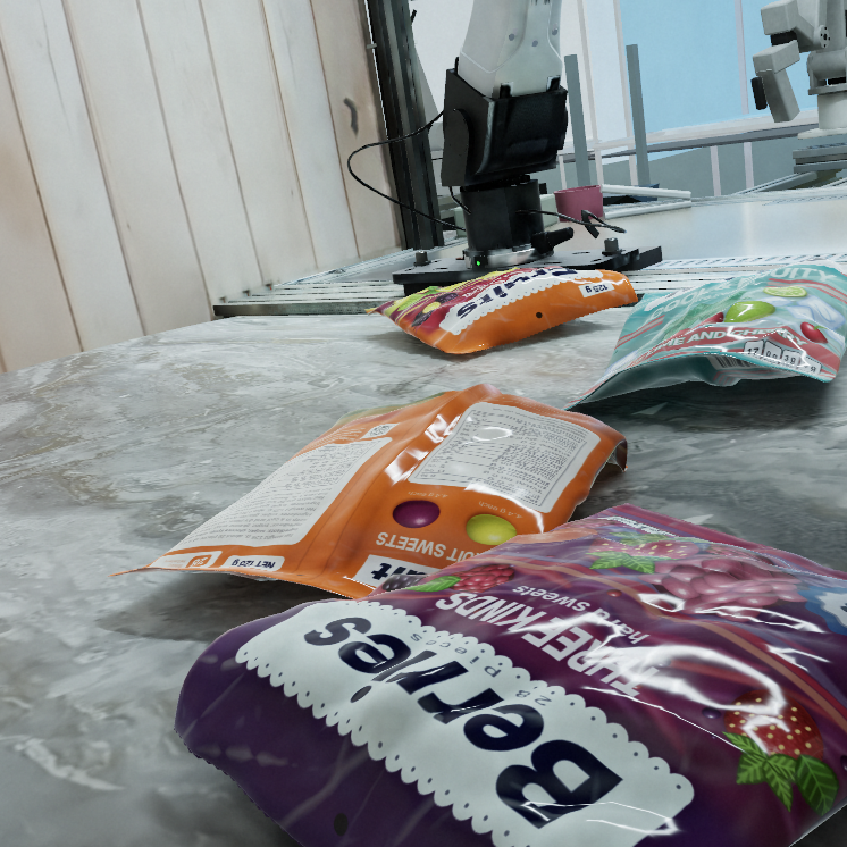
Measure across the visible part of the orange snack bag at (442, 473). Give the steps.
Physical size ≈ 14.7 cm
Opposite edges: (168, 572), (596, 418)
Apparent size = √((596 − 168)² + (572 − 418)²) = 455 px
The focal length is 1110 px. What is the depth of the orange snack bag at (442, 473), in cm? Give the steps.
Depth = focal length × physical size / apparent size = 1110 × 14.7 / 455 = 35.9 cm
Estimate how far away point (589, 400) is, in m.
0.476
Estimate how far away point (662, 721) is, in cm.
18.4
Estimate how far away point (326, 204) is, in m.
1.158
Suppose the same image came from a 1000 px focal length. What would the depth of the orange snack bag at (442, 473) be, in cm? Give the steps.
Depth = focal length × physical size / apparent size = 1000 × 14.7 / 455 = 32.3 cm
